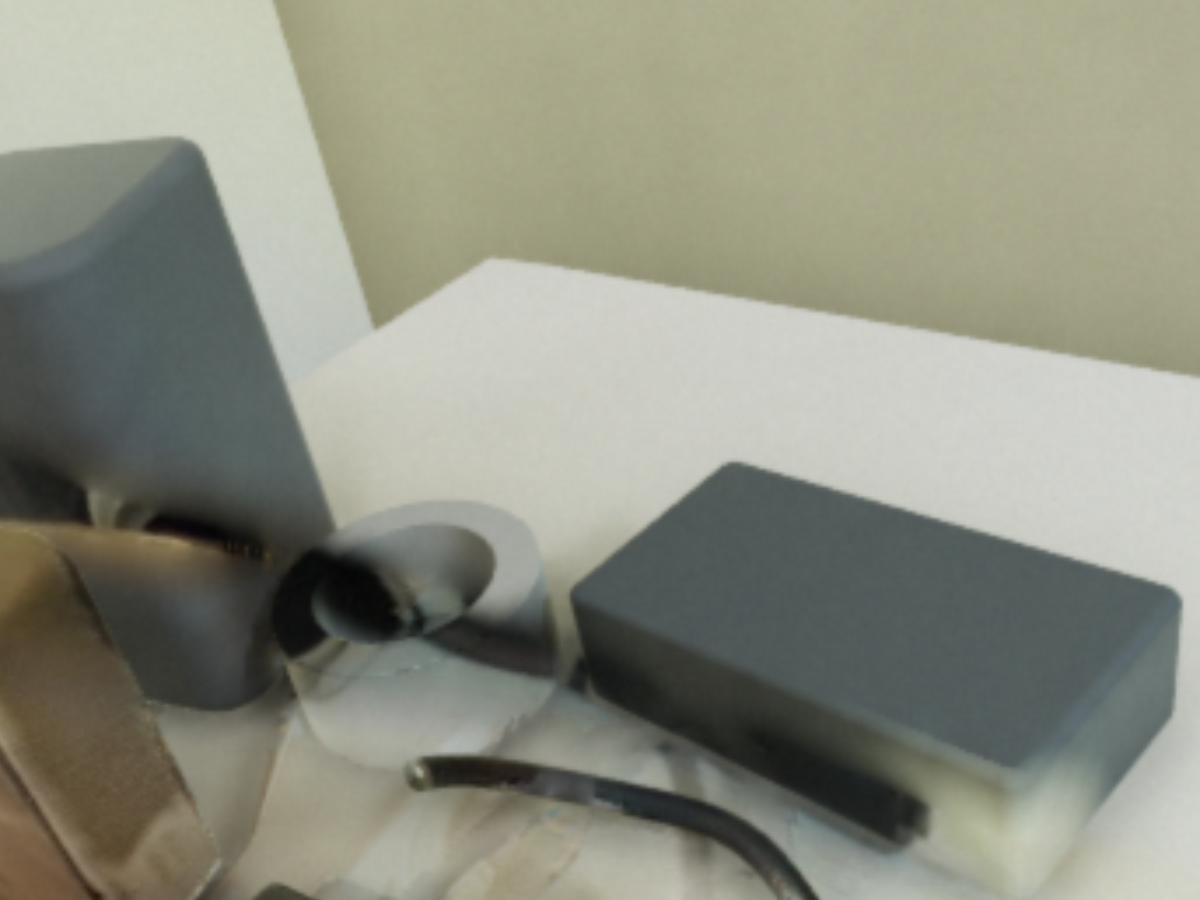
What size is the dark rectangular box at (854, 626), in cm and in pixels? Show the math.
Actual span ≈ 7.9 cm
Edge pixels: (649, 525), (1133, 764)
Span in pixels = √((1133 - 649)² + (764 - 525)²) = 540 px
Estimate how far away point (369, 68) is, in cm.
39.0
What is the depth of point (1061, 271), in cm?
27.8
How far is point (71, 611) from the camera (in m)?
0.18
